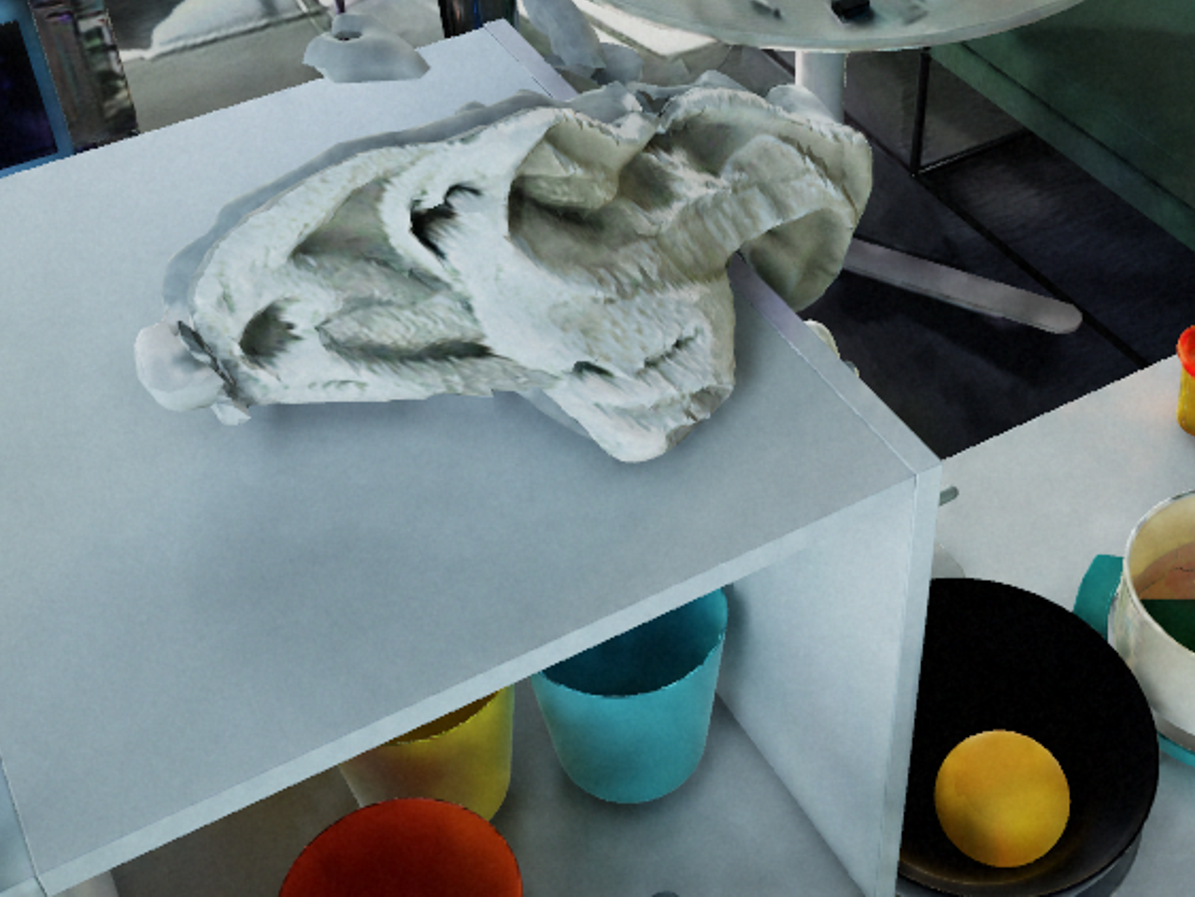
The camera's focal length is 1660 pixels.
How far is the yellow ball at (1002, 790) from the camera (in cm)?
76.2
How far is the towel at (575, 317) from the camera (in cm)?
45.8
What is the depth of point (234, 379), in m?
0.465
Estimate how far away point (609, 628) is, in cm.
41.7
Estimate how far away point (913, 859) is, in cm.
78.9
